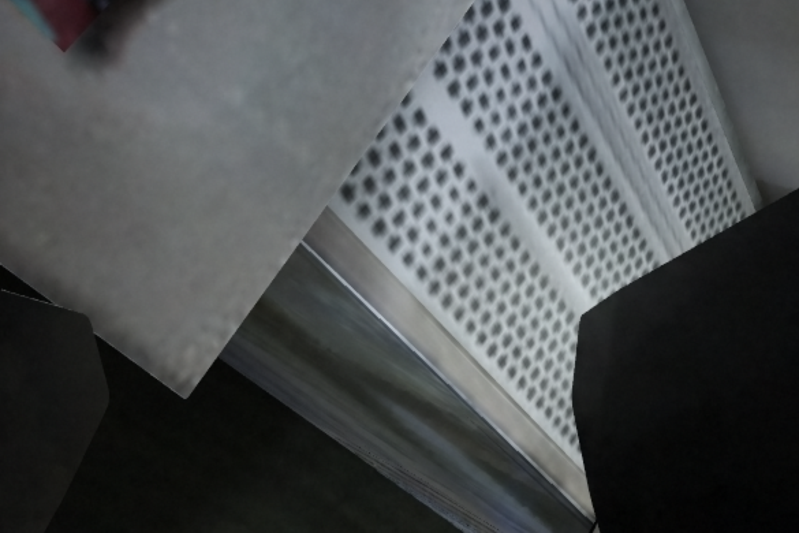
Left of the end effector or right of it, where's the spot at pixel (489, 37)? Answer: Right.
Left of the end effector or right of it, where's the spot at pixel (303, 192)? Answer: Left.
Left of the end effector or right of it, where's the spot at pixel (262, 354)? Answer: Left.
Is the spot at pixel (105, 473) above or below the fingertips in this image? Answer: Below.
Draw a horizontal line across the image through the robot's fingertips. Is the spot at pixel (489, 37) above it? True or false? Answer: True.
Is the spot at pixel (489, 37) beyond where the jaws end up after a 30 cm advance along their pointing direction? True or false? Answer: False.
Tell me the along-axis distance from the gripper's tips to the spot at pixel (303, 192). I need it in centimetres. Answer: About 6.0 cm.
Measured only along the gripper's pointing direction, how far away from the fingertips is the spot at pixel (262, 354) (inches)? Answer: About 10.3 in.
